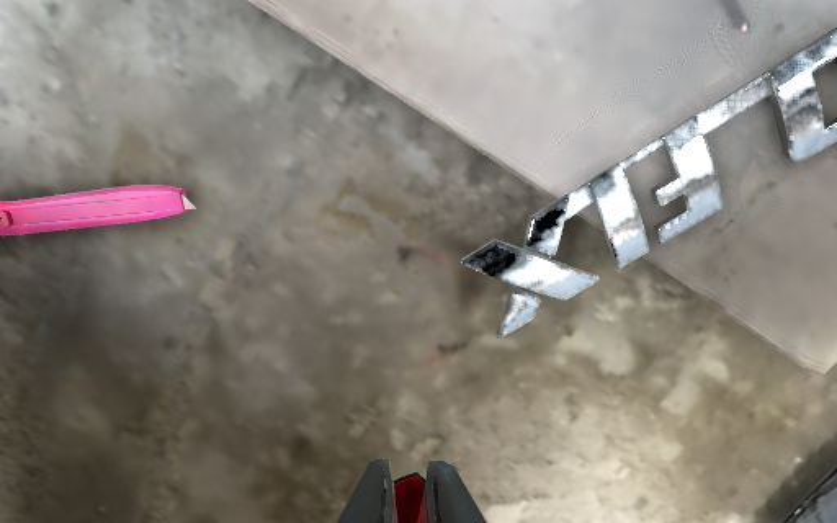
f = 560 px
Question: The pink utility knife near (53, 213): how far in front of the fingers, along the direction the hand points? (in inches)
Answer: Approx. 6.3 in.

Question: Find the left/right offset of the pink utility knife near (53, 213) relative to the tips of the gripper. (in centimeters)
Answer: 15.0 cm to the left.

